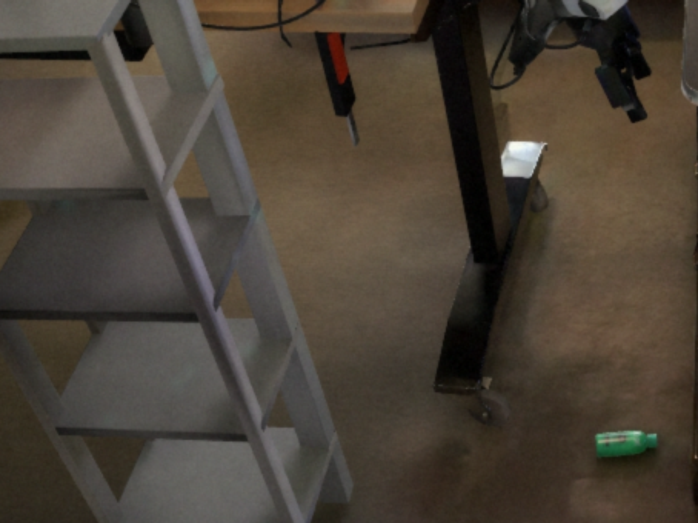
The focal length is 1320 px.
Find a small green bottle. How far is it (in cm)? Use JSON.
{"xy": [614, 445], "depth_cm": 212.4}
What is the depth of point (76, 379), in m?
1.868
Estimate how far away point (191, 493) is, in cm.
201.7
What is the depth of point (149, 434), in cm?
178.3
